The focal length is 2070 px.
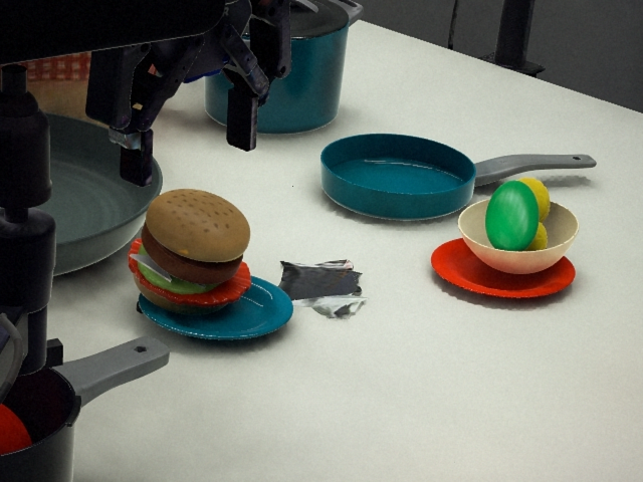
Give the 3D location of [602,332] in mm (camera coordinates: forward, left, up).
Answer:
(1326, -180, -59)

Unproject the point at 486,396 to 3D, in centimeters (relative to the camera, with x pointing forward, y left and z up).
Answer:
(124.1, -9.9, -9.3)

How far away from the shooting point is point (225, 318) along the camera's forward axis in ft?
4.281

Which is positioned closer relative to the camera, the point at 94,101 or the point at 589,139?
the point at 94,101

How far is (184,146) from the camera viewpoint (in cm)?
157.1

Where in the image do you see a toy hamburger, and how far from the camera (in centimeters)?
(189,255), 127.6 centimeters

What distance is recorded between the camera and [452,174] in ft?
5.054

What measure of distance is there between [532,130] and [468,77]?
0.121 meters

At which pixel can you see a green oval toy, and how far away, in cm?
(528,207), 137.7 cm

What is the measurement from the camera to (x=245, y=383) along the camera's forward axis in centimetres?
123.9

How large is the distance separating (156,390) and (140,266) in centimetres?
10.4

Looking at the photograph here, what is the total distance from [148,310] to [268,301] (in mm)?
82

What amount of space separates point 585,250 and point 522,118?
248mm

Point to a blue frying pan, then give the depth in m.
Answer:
(359, 167), 1.549 m

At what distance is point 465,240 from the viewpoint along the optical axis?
1.380 metres

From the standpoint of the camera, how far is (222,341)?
1.285 meters

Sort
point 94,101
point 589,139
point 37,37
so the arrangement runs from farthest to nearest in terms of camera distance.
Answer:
point 589,139, point 94,101, point 37,37

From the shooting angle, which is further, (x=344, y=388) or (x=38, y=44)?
(x=344, y=388)

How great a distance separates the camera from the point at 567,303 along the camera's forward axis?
4.466 ft

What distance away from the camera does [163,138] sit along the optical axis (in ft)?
5.196
